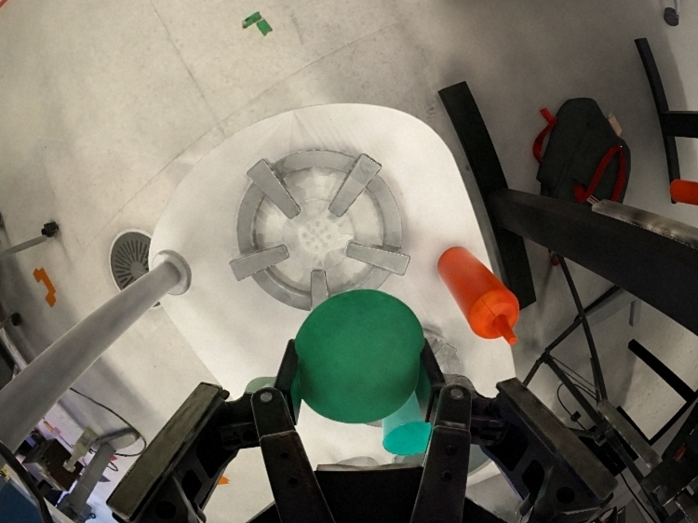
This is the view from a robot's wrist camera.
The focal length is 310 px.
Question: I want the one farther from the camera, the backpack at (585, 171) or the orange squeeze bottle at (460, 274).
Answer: The backpack

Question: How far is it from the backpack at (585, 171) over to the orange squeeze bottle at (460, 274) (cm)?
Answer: 67.3 centimetres

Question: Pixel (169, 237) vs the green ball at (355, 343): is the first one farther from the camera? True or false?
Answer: True

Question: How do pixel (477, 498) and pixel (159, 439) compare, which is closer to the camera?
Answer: Pixel (159, 439)

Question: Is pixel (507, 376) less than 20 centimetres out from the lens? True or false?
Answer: False

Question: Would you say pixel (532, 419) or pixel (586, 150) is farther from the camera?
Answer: Pixel (586, 150)

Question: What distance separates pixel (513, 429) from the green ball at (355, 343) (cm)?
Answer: 7.2 centimetres

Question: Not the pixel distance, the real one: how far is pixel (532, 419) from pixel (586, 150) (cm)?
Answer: 79.9 centimetres

